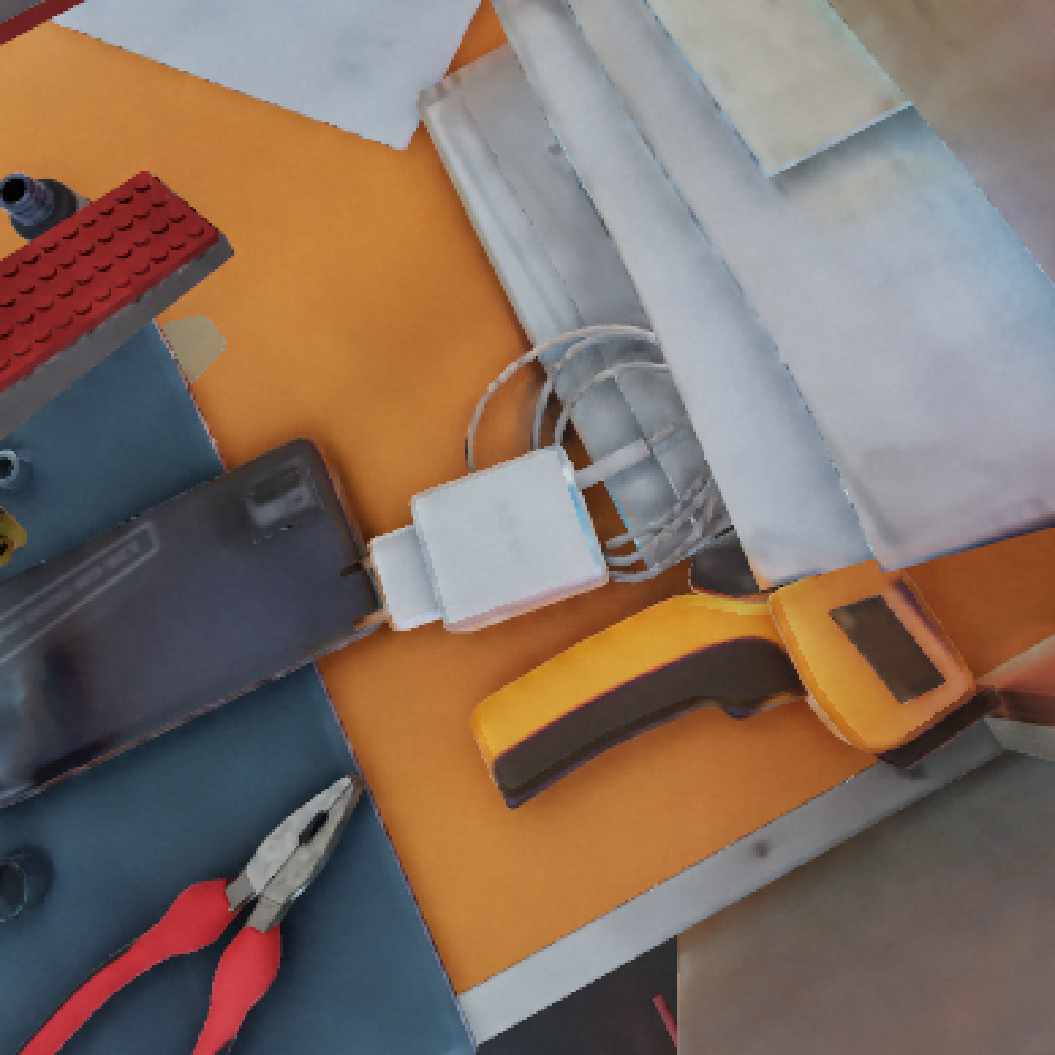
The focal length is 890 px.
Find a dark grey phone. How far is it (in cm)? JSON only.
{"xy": [63, 624], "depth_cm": 32.5}
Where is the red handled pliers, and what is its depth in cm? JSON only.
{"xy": [240, 977], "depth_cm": 28.4}
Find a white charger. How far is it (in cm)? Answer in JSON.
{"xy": [474, 566], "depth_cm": 29.3}
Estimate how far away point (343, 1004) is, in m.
0.293
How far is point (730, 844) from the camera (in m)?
0.292
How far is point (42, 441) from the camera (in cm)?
35.4
